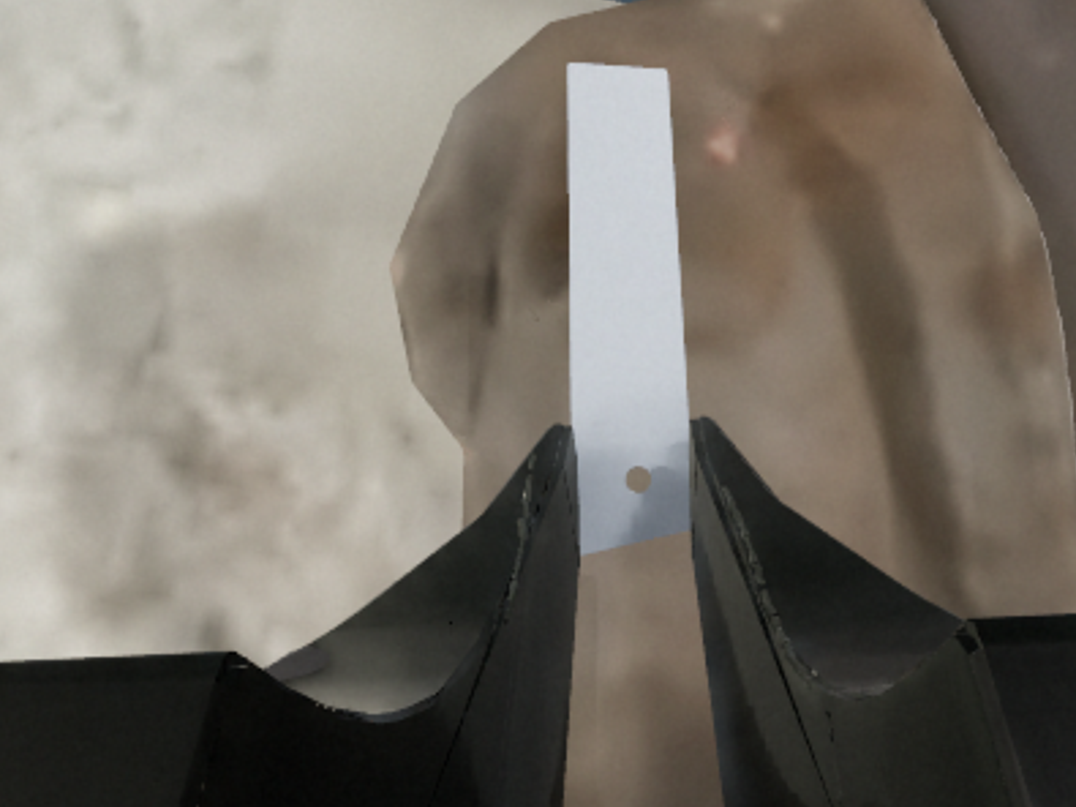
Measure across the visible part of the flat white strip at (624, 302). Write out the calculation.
Real span ≈ 7.0 cm
Opposite edges: (613, 66), (636, 541)
Span in the image = √((636 − 613)² + (541 − 66)²) = 476 px
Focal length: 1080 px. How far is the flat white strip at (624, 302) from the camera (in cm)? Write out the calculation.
Distance from the camera = focal length × real span / span in the image = 1080 × 7.0 / 476 = 15.9 cm
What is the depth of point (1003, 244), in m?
0.203
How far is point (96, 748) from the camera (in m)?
0.033
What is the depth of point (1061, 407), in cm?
19.9
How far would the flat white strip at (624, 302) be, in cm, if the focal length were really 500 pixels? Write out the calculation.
Distance from the camera = focal length × real span / span in the image = 500 × 7.0 / 476 = 7.4 cm
